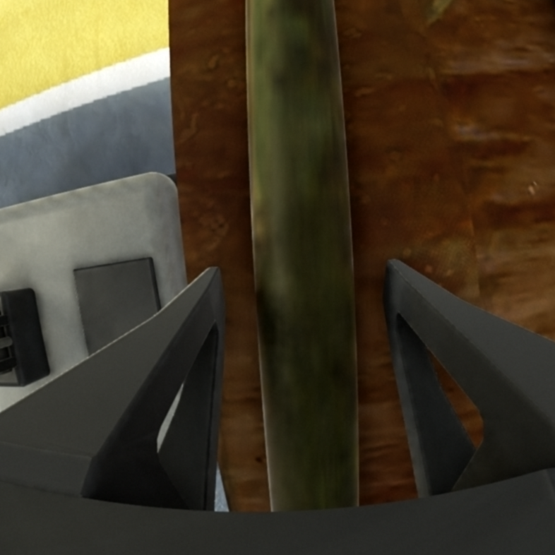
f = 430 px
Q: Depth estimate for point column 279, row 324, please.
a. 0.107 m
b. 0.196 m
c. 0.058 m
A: a
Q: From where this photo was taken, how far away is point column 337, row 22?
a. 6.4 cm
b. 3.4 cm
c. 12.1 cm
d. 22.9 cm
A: c
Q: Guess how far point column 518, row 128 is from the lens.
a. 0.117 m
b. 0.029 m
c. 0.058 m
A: a
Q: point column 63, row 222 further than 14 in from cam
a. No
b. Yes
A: b
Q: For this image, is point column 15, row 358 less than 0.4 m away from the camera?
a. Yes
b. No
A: b
